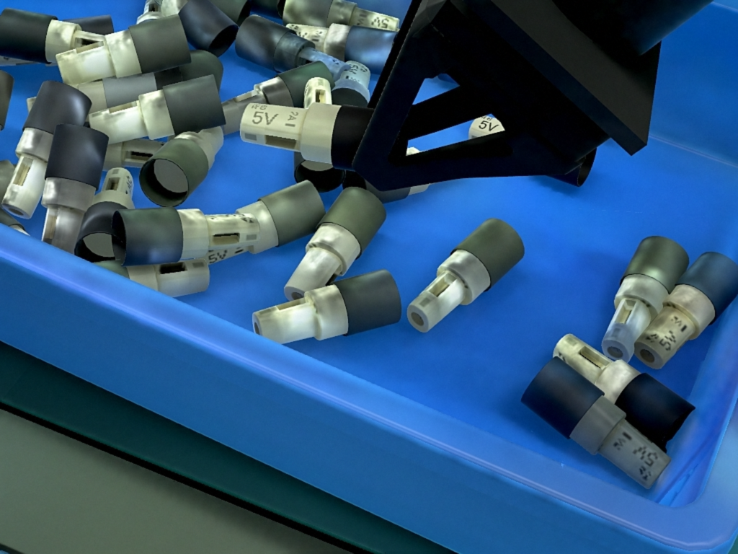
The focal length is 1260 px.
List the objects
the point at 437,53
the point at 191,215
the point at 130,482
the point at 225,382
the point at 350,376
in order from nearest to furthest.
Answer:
the point at 437,53
the point at 350,376
the point at 225,382
the point at 130,482
the point at 191,215

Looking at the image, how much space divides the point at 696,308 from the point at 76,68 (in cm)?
28.0

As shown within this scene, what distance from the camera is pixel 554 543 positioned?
0.398 metres

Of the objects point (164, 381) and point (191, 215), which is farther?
point (191, 215)

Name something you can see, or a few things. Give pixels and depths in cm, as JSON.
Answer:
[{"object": "cream component", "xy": [315, 134], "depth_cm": 42.6}, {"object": "assembly", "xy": [460, 278], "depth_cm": 50.2}]

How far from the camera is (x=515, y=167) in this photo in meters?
0.390

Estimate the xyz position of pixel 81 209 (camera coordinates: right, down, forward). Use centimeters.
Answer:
(-11.6, -2.7, 50.8)

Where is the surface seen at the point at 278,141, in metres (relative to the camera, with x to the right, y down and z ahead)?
(-0.031, -0.047, 0.437)

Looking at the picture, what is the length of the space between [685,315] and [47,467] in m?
0.252

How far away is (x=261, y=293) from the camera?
0.512 metres

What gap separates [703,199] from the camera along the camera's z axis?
0.572 m

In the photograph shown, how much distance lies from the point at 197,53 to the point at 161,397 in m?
0.195

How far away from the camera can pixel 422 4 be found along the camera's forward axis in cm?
36.5

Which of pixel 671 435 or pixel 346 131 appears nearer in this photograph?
pixel 346 131

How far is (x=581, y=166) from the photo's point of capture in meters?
0.574

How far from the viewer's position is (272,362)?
0.392 meters

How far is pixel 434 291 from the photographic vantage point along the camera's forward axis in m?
0.502

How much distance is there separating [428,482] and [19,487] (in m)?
0.148
